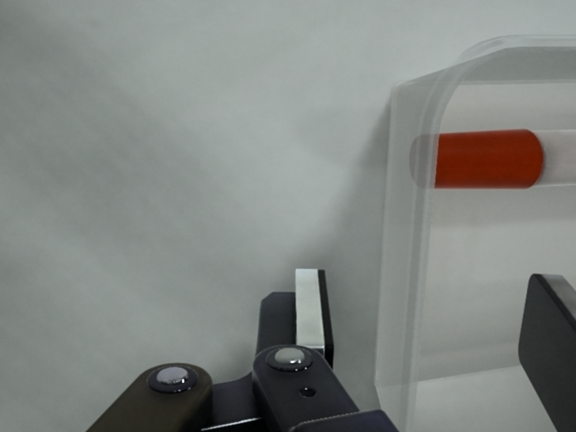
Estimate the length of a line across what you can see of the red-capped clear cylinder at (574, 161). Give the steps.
Real size ≈ 1.5 cm
Edges: (574, 129), (574, 184)
Size in pixels = 184 - 129 = 55 px
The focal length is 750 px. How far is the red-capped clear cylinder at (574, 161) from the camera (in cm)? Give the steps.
Distance = focal length · real size / size in pixels = 750 · 1.5 / 55 = 20.5 cm
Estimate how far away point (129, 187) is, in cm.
17.5
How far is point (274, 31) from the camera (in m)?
0.175
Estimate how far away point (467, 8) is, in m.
0.189
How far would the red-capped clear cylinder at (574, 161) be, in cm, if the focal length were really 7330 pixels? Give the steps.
Distance = focal length · real size / size in pixels = 7330 · 1.5 / 55 = 199.9 cm
